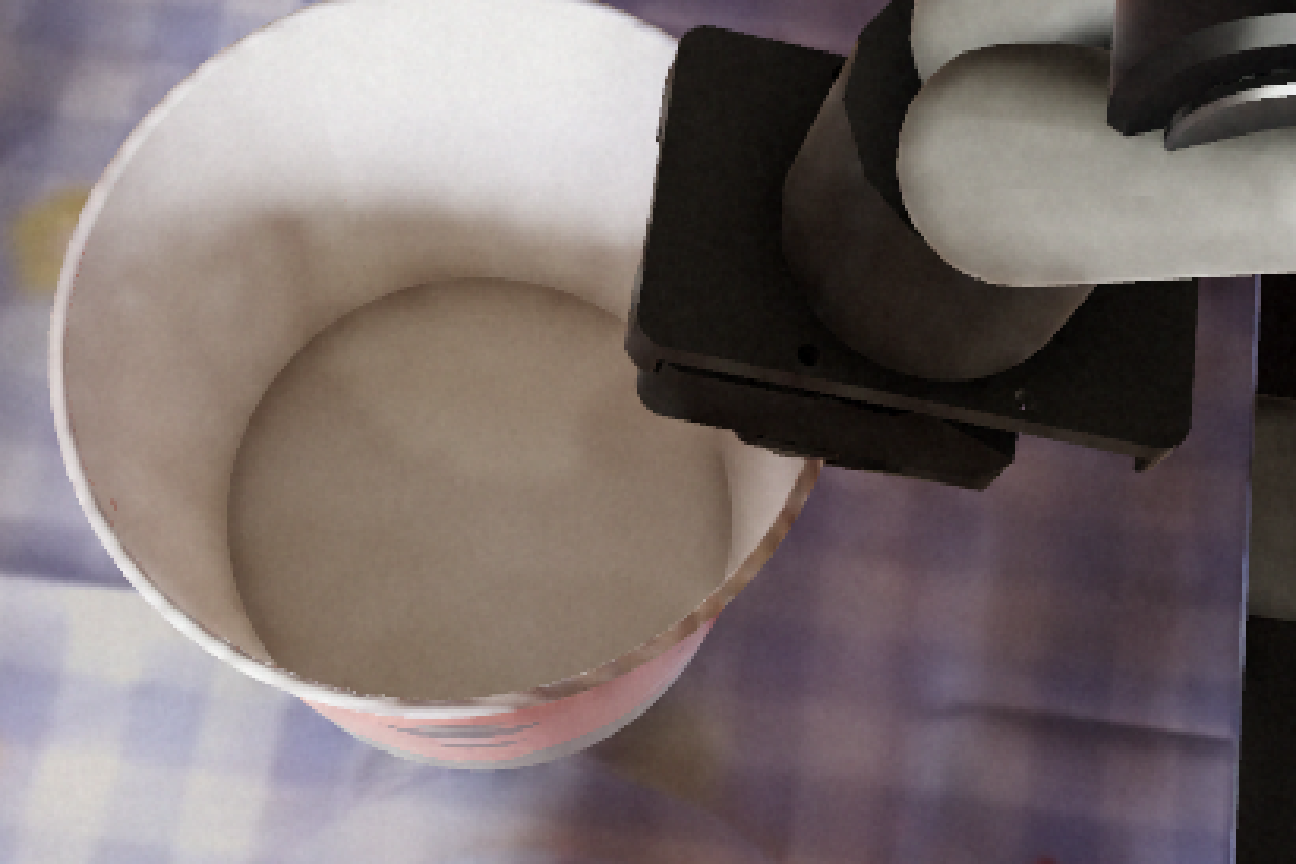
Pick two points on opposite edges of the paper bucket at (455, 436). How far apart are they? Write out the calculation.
Real size ≈ 17.9 cm
Edges: (288, 13), (546, 762)
Apparent size = sqrt((546 - 288)^2 + (762 - 13)^2) = 792 px
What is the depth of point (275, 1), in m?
0.742
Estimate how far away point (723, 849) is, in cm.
64.8
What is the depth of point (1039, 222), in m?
0.362
